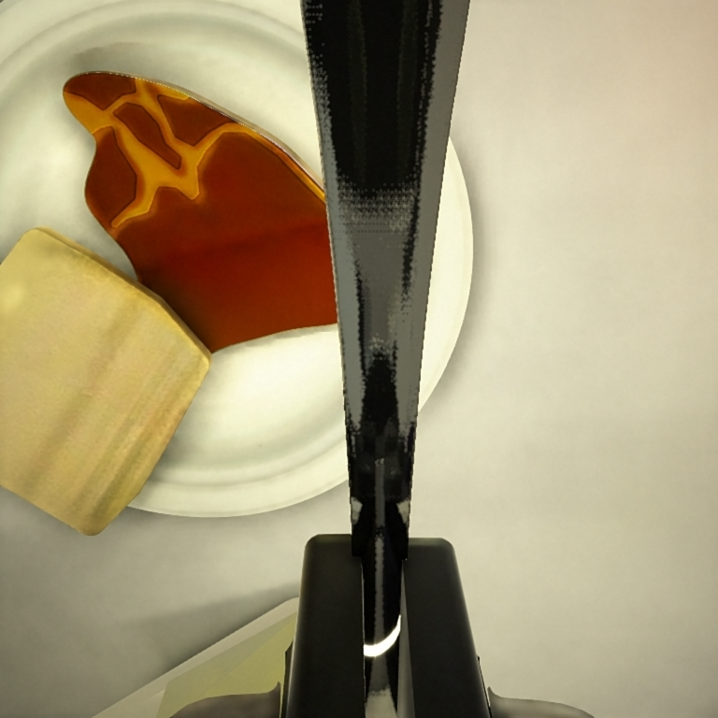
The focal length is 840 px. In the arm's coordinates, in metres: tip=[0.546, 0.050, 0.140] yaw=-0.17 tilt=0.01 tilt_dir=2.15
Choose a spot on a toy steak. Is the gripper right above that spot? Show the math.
Toy steak: pixel (222, 229)
Spot straight below the gripper: (368, 320)
Offset right in the picture ≈ -0.039 m
Offset up in the picture ≈ 0.028 m
Picture right, in the arm's axes = (cos(yaw), sin(yaw)) = (cos(-0.17), sin(-0.17)) = (0.986, -0.169)
Picture up, in the arm's axes = (-sin(yaw), cos(yaw)) = (0.169, 0.986)
Move = offset right · picture right + offset up · picture up = -0.039 · (0.986, -0.169) + 0.028 · (0.169, 0.986) = (-0.034, 0.034) m
New position = tip + move = (0.546, 0.050) + (-0.034, 0.034) = (0.512, 0.084) m
Length of the move = √((-0.034)² + 0.034²) = 0.048 m
Lined up (within 0.02 m)? 0.048 ≥ 0.02, so no
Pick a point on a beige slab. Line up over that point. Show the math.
Beige slab: pixel (110, 403)
Spot straight below the gripper: (368, 320)
Offset right in the picture ≈ -0.071 m
Offset up in the picture ≈ -0.019 m
Picture right, in the arm's axes = (cos(yaw), sin(yaw)) = (cos(-0.17), sin(-0.17)) = (0.986, -0.169)
Picture up, in the arm's axes = (-sin(yaw), cos(yaw)) = (0.169, 0.986)
Move = offset right · picture right + offset up · picture up = -0.071 · (0.986, -0.169) + (-0.019) · (0.169, 0.986) = (-0.073, -0.007) m
New position = tip + move = (0.546, 0.050) + (-0.073, -0.007) = (0.473, 0.043) m
Length of the move = √((-0.073)² + (-0.007)²) = 0.073 m
Lined up before the move (within 0.02 m)? 0.073 ≥ 0.02, so no
